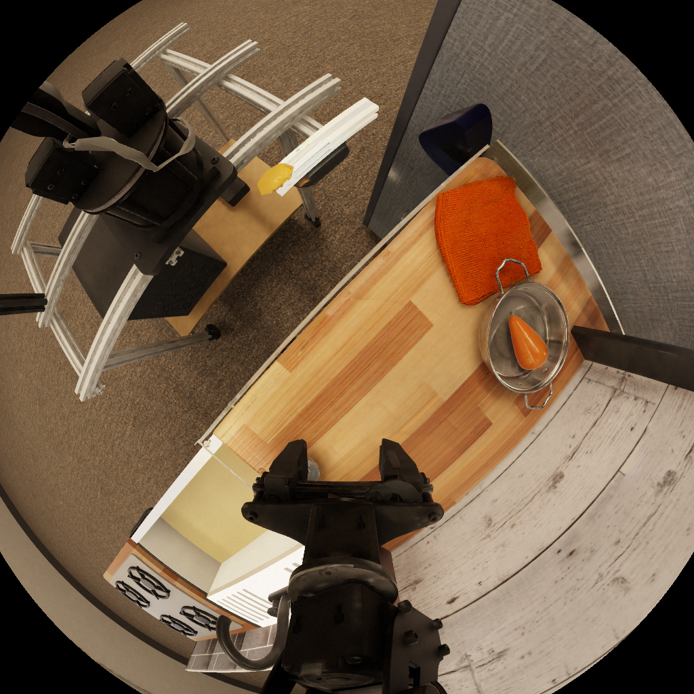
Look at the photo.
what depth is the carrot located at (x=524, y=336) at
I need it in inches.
Depth: 8.2 in.
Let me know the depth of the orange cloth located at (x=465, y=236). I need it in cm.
I'd estimate 20.8 cm.
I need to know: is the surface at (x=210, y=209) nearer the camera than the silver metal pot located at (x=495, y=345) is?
no
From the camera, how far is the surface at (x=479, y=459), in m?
0.250 m from the camera.
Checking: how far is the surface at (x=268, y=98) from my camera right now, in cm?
That's 21.9 cm.
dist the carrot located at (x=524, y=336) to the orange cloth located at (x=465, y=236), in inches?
Roughly 4.0 in in a straight line.
